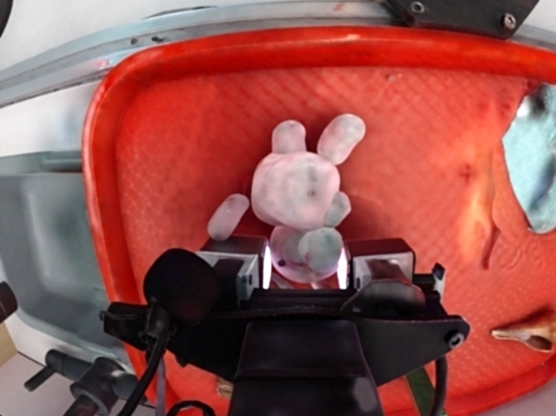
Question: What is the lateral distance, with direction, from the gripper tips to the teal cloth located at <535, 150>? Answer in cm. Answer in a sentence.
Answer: The lateral offset of the teal cloth located at <535, 150> from the gripper fingertips is 15.5 cm right.

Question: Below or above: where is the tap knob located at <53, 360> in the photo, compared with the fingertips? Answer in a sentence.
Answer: The tap knob located at <53, 360> appears below the fingertips in the photo.

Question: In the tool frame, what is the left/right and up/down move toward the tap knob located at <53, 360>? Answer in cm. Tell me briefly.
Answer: You'd move 24.0 cm left and 14.1 cm down.

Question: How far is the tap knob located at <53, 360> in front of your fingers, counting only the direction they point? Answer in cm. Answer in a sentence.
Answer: To be level with the tap knob located at <53, 360>, the gripper must still advance 0.8 cm.

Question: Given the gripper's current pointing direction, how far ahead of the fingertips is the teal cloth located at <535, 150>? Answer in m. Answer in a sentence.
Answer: Counting only the direction the gripper points, the teal cloth located at <535, 150> is ahead of the jaw tips by 0.018 m.

